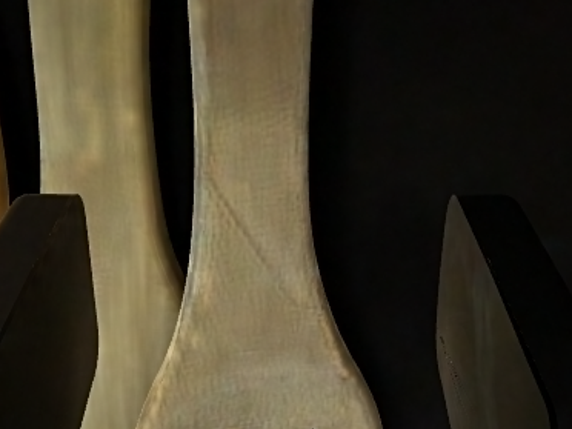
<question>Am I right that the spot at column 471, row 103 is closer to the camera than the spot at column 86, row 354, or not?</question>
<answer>No.</answer>
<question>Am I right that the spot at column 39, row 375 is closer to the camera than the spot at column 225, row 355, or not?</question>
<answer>Yes.</answer>
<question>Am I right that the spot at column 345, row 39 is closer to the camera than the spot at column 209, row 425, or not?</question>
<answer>Yes.</answer>
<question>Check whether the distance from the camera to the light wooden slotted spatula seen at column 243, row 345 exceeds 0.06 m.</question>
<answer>Yes.</answer>
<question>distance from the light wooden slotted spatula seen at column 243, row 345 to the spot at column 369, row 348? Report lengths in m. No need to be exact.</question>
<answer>0.03 m.</answer>
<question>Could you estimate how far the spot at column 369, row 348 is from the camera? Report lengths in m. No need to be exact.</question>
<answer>0.17 m.</answer>
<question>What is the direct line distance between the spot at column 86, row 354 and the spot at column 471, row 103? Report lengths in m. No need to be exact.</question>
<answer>0.08 m.</answer>
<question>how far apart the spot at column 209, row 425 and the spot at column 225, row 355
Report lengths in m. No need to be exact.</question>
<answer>0.02 m.</answer>
